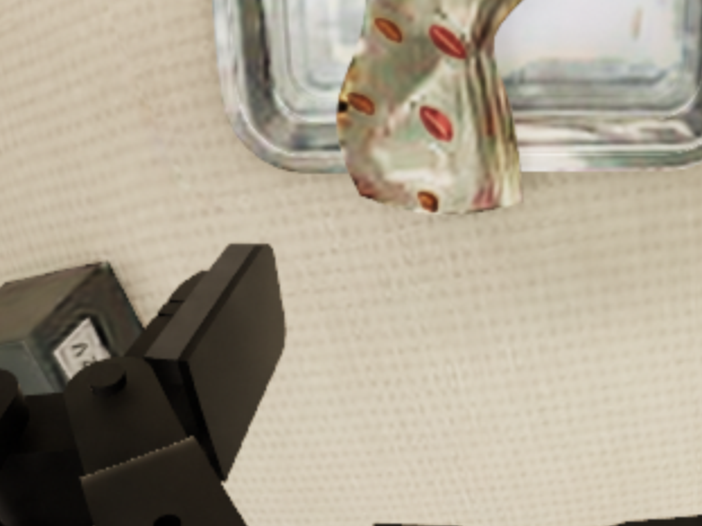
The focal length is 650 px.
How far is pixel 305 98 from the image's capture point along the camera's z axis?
13.10 inches

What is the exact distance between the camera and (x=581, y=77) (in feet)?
0.978

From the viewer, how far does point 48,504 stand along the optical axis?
0.077m

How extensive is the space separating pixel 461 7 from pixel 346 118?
0.073 metres

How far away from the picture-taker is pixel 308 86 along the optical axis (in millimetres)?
329

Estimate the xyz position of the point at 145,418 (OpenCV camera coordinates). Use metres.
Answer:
(-0.024, 0.018, 0.071)

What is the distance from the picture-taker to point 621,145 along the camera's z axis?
0.298 m

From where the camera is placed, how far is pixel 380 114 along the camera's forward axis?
0.288 m

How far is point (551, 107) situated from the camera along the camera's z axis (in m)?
0.309

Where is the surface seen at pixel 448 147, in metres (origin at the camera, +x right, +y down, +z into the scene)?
(0.043, -0.051, 0.286)

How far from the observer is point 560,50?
29.4cm

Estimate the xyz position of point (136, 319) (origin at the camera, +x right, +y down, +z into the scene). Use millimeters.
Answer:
(-144, 39, 422)

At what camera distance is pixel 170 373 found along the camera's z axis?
0.084 metres
